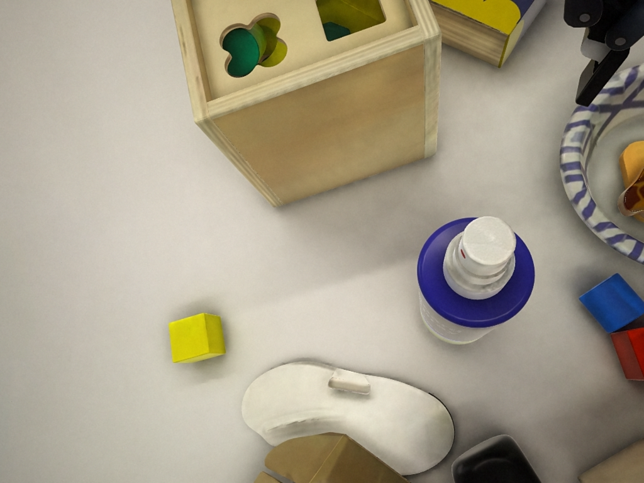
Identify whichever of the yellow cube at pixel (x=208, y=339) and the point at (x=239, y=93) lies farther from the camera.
the yellow cube at pixel (x=208, y=339)
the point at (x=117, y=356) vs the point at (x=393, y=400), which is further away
the point at (x=117, y=356)
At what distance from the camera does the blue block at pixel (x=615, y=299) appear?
approximately 295 millimetres
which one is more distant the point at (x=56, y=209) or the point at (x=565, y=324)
the point at (x=56, y=209)
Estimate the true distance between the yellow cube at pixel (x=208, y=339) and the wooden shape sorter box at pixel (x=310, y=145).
approximately 158 millimetres
